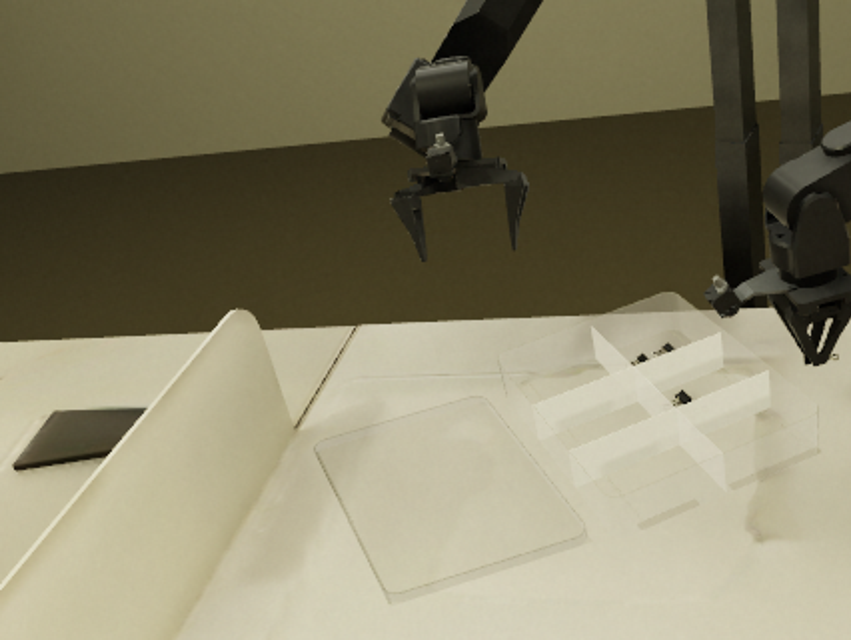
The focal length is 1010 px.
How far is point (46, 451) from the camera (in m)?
1.27
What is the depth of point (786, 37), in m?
1.34
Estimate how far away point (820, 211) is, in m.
0.93
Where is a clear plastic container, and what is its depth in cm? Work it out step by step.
Location: (764, 419)
Opposite edges: (548, 451), (761, 360)
Apparent span = sqrt((761 - 548)^2 + (451 - 360)^2) = 232 px
Physical span: about 25.7 cm
Depth = focal length * physical span / apparent span = 1010 * 25.7 / 232 = 111.9 cm
